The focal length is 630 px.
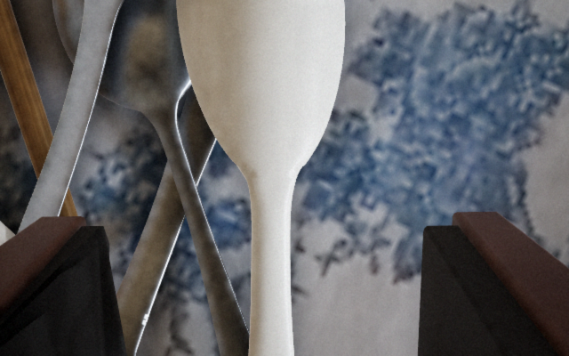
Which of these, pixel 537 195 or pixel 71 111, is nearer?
pixel 71 111

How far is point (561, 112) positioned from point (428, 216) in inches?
1.52

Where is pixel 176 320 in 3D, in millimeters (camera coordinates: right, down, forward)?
(-24, 31, 139)

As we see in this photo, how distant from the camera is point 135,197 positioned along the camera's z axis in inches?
5.42

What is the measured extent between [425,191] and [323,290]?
0.104ft

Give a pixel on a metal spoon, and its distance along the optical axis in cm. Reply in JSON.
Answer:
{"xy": [57, 175], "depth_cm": 12.3}

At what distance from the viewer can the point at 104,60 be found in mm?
120

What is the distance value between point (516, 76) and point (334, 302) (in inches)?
2.56

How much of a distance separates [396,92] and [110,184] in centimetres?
6.6

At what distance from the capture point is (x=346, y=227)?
14.1 cm

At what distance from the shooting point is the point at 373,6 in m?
0.140

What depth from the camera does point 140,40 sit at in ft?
0.413

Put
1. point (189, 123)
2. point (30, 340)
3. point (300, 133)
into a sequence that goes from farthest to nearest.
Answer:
point (189, 123) > point (300, 133) > point (30, 340)

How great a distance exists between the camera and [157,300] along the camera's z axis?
5.46 inches

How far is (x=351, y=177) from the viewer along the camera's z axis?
0.141 metres

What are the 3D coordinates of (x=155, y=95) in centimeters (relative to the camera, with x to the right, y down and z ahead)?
(-2.6, -1.7, 12.9)

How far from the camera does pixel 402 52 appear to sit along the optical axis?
0.461ft

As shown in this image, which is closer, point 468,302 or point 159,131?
point 468,302

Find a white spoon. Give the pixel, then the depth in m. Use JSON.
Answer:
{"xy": [269, 52], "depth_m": 0.111}
